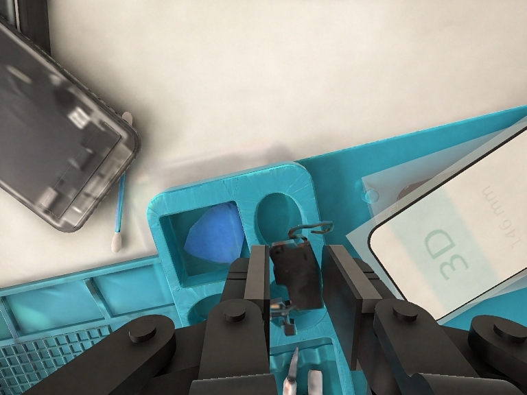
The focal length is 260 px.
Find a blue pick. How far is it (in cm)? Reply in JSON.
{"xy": [213, 230], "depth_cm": 14.7}
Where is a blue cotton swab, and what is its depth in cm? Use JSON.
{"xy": [114, 248], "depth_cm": 14.9}
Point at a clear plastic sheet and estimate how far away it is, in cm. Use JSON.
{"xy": [376, 186], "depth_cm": 13.6}
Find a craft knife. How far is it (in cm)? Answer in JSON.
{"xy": [290, 384], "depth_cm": 16.1}
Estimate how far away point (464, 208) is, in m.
0.14
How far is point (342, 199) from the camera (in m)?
0.14
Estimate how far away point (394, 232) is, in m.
0.14
